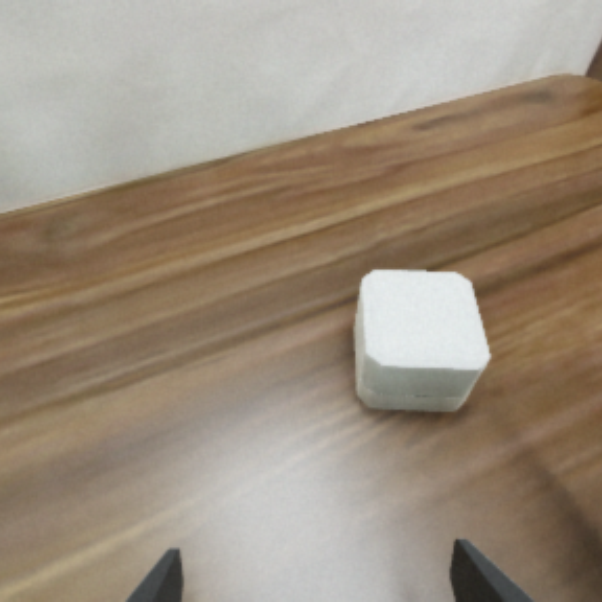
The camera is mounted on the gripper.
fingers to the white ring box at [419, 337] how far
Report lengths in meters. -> approx. 0.093 meters
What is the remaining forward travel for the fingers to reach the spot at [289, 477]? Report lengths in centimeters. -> approx. 6.0 centimeters
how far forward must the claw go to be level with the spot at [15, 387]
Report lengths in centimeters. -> approx. 9.8 centimeters
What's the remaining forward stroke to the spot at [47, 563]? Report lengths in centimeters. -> approx. 3.4 centimeters
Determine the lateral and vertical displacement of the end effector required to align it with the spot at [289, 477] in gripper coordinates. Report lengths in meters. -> 0.007 meters left and 0.026 meters down
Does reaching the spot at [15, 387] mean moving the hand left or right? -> left
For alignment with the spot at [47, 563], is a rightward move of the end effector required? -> no
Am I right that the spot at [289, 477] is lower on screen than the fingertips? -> no
